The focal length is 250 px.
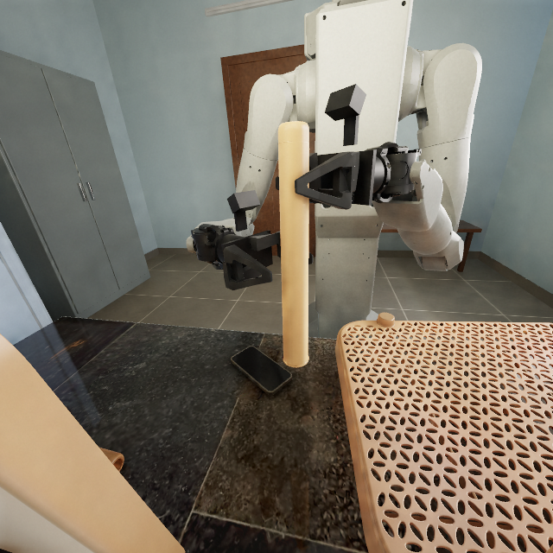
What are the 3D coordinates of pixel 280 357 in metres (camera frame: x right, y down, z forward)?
(0.010, 0.217, 0.664)

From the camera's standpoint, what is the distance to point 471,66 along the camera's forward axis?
55.1 cm

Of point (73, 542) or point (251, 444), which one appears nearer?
point (73, 542)

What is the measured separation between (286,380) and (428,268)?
517mm

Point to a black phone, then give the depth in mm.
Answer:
[251, 360], 644 mm

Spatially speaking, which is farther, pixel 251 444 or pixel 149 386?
pixel 149 386

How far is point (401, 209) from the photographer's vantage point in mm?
446

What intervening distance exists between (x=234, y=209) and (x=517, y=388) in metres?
0.52

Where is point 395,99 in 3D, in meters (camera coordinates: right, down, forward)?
(0.258, -0.384, 0.537)

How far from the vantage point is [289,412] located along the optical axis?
515 millimetres

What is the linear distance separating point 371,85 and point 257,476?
793 millimetres

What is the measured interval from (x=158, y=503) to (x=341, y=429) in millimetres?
328

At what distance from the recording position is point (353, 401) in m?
0.38

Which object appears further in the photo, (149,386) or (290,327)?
(149,386)

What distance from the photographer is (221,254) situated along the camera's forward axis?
1.425 feet

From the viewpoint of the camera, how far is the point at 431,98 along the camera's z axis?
588mm

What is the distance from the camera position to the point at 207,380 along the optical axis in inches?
23.80

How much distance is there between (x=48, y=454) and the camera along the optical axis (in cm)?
14.2
